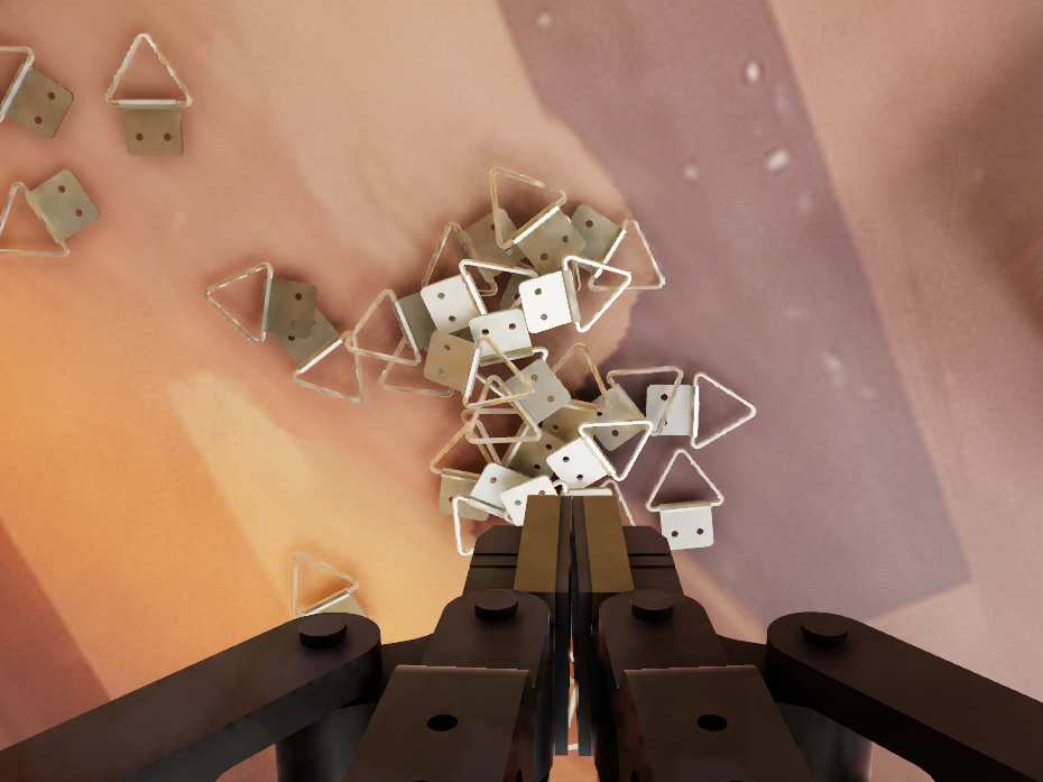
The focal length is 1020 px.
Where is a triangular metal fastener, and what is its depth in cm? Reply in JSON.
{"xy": [344, 597], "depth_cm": 29.5}
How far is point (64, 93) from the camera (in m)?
0.260
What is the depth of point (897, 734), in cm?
9.6
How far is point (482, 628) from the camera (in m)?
0.110
